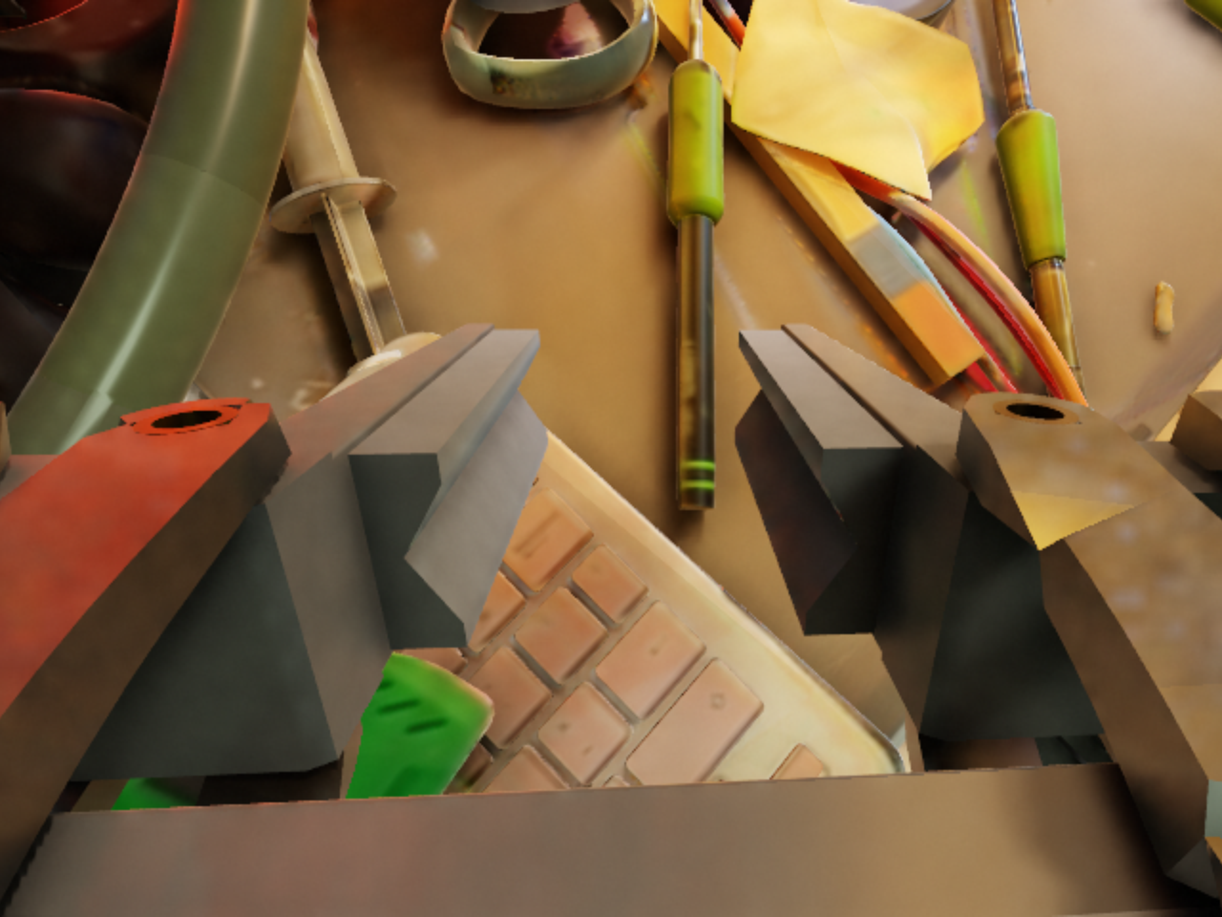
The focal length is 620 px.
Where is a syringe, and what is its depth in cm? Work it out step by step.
Location: (317, 128)
Edges: (278, 229), (381, 179)
Size in pixels = sqrt((381 - 278)**2 + (229 - 179)**2) = 114 px
Physical size ~ 2.8 cm
Distance = focal length * physical size / size in pixels = 620 * 2.8 / 114 = 15.2 cm
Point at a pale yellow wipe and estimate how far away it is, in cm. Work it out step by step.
Location: (810, 54)
Edges: (743, 43), (975, 130)
Size in pixels = sqrt((975 - 743)**2 + (130 - 43)**2) = 248 px
Physical size ~ 6.7 cm
Distance = focal length * physical size / size in pixels = 620 * 6.7 / 248 = 16.8 cm
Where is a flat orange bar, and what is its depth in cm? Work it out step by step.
Location: (881, 272)
Edges: (800, 217), (845, 180)
Size in pixels = sqrt((845 - 800)**2 + (217 - 180)**2) = 58 px
Physical size ~ 1.5 cm
Distance = focal length * physical size / size in pixels = 620 * 1.5 / 58 = 16.0 cm
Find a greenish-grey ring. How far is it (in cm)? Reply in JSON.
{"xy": [520, 90], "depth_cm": 15.9}
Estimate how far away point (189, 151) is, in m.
0.098
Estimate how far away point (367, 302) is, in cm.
14.2
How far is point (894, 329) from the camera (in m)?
0.159
